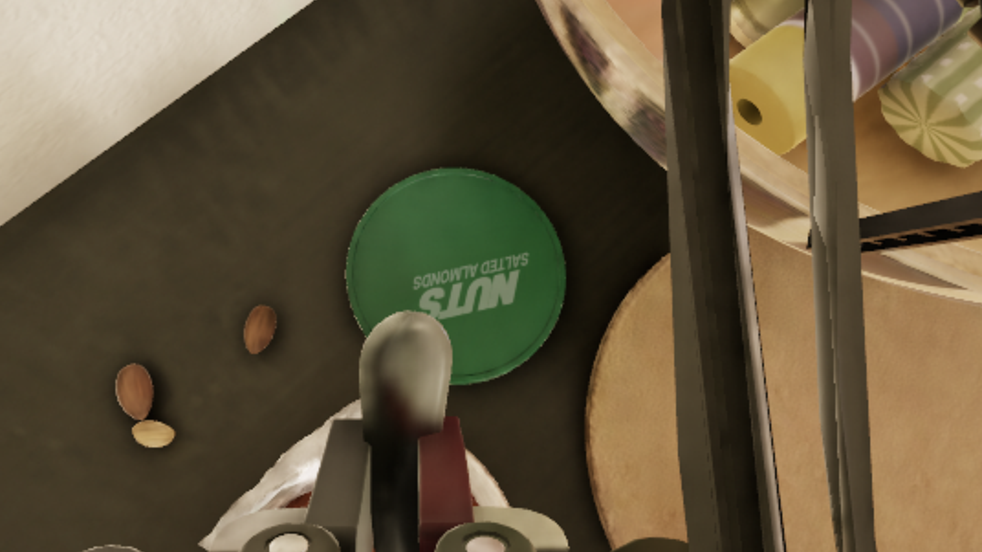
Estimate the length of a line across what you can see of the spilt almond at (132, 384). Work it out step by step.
True size ≈ 2.1 cm
Edges: (128, 365), (142, 419)
Size in the image = √((142 - 128)² + (419 - 365)²) = 56 px
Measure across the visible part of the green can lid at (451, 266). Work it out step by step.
True size ≈ 8.8 cm
Edges: (362, 215), (553, 326)
Size in the image = √((553 - 362)² + (326 - 215)²) = 221 px
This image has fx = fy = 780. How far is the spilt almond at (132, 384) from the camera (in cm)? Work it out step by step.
Distance from the camera = focal length · true size / size in the image = 780 · 2.1 / 56 = 29.2 cm
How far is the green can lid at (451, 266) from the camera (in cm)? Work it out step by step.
Distance from the camera = focal length · true size / size in the image = 780 · 8.8 / 221 = 31.1 cm
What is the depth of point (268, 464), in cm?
29.3
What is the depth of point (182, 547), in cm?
28.3
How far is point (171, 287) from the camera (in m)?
0.31
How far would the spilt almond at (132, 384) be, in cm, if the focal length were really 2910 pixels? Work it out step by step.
Distance from the camera = focal length · true size / size in the image = 2910 · 2.1 / 56 = 109.1 cm
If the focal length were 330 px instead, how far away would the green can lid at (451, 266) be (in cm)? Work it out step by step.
Distance from the camera = focal length · true size / size in the image = 330 · 8.8 / 221 = 13.1 cm
